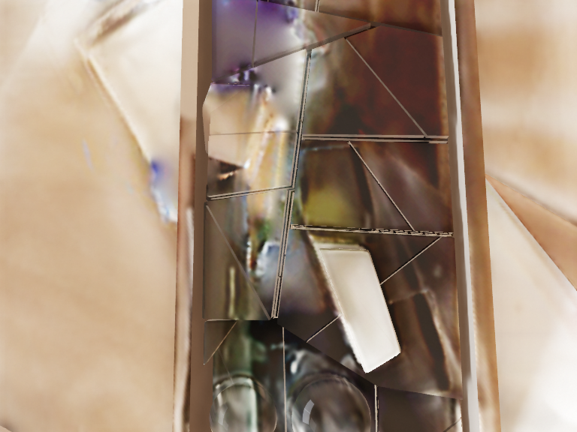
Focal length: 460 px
Query: Camera-to-surface at 331,215 range in cm? Answer in JSON.
Result: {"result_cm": 14.0}
Query: From this vantage point, how far off is the surface at 280,405 in cm? Answer in JSON.
Result: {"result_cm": 15.1}
Query: Is the surface at 180,181 in excess of 26 cm from the lens? Answer in JSON.
Result: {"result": false}
Query: What distance is the surface at 285,172 from the camera at in cm? Answer in JSON.
Result: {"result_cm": 14.1}
Query: For the log: distance between the surface at 180,181 and the surface at 285,172 in cm? Answer in JSON.
Result: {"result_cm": 3.3}
